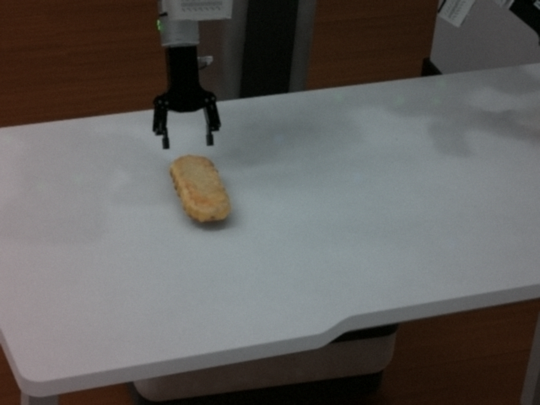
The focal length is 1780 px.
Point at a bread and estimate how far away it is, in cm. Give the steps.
Position in the image: (200, 186)
Endpoints: (178, 197), (220, 179)
Size in pixels = √((220 − 178)² + (197 − 179)²) = 46 px
True size ≈ 6.6 cm
Distance from the camera = focal length × true size ÷ size in pixels = 1780 × 6.6 ÷ 46 = 255.4 cm
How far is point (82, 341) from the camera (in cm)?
227.0
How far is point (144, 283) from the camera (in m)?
2.386
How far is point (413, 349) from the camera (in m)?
3.535
